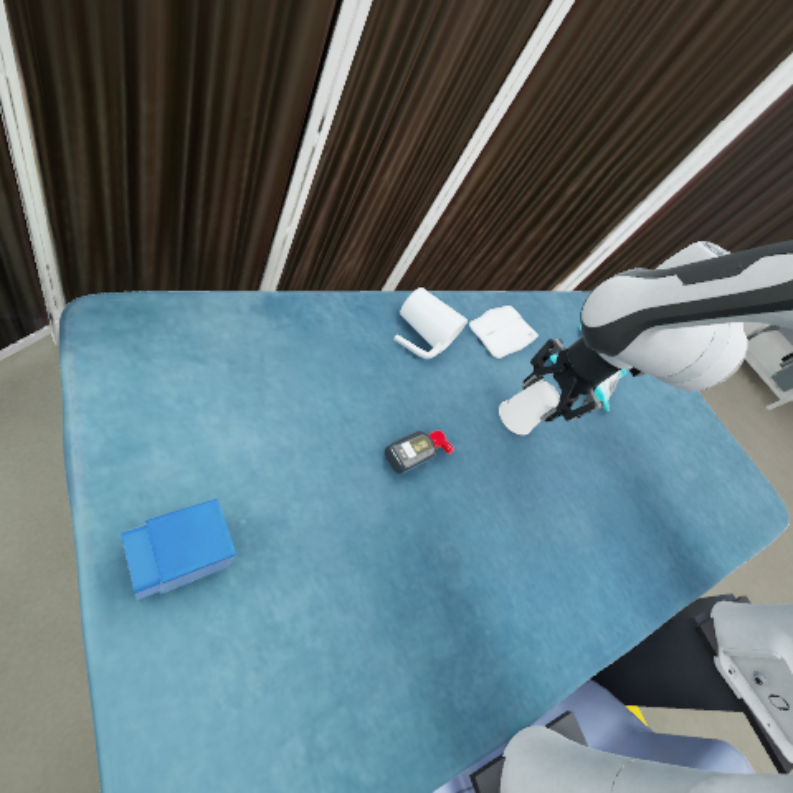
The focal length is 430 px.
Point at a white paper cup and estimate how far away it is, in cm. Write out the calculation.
Location: (517, 407)
Edges: (506, 426), (550, 385)
Apparent size = √((550 - 506)² + (426 - 385)²) = 60 px
True size ≈ 10.6 cm
Distance = focal length × true size / apparent size = 430 × 10.6 / 60 = 76.0 cm
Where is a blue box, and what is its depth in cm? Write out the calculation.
Location: (151, 554)
Edges: (166, 513), (188, 582)
Apparent size = √((188 - 166)² + (582 - 513)²) = 72 px
True size ≈ 7.7 cm
Distance = focal length × true size / apparent size = 430 × 7.7 / 72 = 46.0 cm
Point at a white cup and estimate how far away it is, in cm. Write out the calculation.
Location: (423, 318)
Edges: (401, 309), (450, 343)
Apparent size = √((450 - 401)² + (343 - 309)²) = 60 px
True size ≈ 12.2 cm
Distance = focal length × true size / apparent size = 430 × 12.2 / 60 = 87.4 cm
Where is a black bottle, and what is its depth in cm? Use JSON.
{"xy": [400, 453], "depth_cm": 64.3}
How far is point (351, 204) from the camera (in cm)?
117.3
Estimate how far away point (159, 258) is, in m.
1.134
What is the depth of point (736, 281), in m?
0.370
